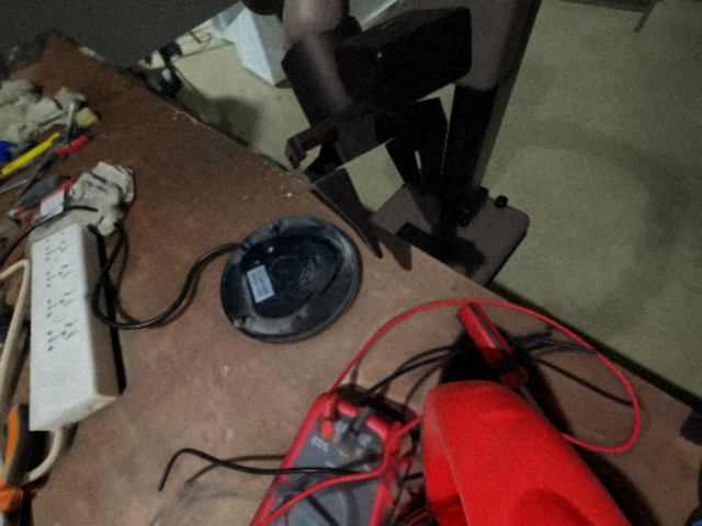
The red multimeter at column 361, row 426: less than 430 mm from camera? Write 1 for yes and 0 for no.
1
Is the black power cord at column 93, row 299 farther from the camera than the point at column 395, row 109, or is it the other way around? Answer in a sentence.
Between the black power cord at column 93, row 299 and the point at column 395, row 109, the one lying at greater depth is the black power cord at column 93, row 299.
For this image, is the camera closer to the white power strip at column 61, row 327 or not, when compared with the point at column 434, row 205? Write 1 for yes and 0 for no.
0
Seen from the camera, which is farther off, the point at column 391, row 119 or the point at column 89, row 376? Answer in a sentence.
From the camera's viewpoint, the farther of the point at column 391, row 119 and the point at column 89, row 376 is the point at column 89, row 376.
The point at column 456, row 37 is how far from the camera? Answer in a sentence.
The point at column 456, row 37 sits 109 mm from the camera.
